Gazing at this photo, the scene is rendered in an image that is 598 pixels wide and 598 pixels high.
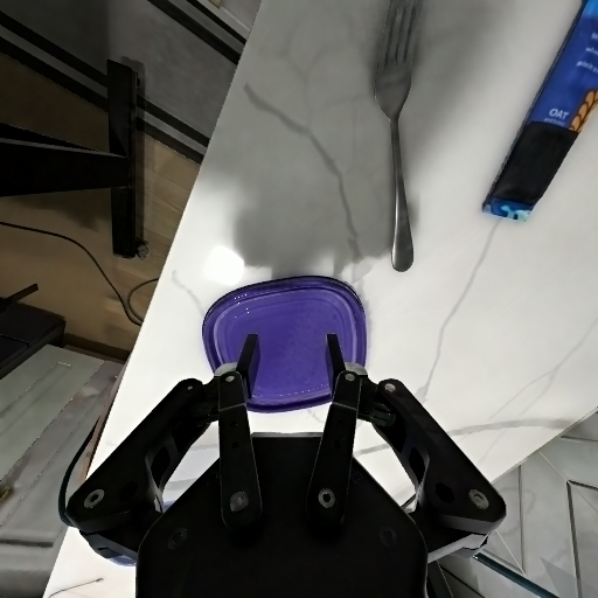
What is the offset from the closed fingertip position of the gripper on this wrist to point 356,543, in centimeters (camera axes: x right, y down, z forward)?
(2.1, 3.8, -10.2)

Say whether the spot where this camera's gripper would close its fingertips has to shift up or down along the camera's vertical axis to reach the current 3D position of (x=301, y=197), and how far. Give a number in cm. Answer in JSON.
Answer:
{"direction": "up", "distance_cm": 11.4}

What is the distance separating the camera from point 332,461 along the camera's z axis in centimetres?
8.4

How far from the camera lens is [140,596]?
6.2 cm

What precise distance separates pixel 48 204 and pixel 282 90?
1282mm

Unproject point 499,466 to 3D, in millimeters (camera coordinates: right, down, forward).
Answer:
(353, 296, 437)

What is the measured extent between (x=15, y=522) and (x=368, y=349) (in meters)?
1.080

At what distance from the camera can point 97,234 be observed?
1.040 meters

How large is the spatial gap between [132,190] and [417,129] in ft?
3.287

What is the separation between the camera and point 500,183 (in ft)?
0.674

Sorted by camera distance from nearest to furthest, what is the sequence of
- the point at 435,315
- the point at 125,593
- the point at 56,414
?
the point at 435,315, the point at 125,593, the point at 56,414

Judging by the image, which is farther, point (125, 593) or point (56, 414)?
point (56, 414)

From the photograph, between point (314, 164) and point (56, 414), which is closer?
point (314, 164)

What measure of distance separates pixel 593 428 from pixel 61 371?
5.244 ft

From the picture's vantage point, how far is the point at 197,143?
0.928 m

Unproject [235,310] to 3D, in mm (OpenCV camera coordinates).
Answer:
(-62, 11, 242)

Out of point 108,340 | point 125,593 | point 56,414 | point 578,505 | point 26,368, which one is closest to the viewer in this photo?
point 578,505

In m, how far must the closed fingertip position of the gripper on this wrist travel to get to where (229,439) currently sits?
0.087

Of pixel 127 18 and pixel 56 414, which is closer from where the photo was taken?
pixel 127 18

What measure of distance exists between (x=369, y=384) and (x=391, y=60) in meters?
0.206

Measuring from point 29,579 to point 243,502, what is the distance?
1051 mm

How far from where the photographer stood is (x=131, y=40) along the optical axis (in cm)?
78.8

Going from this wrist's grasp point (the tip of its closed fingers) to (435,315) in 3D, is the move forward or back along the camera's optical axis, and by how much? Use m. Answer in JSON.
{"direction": "forward", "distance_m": 0.100}

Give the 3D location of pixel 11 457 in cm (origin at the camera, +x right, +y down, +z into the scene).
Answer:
(-88.9, 48.9, 76.4)

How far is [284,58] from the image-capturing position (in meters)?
0.164

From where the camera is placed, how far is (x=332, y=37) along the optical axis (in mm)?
161

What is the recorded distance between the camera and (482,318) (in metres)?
0.281
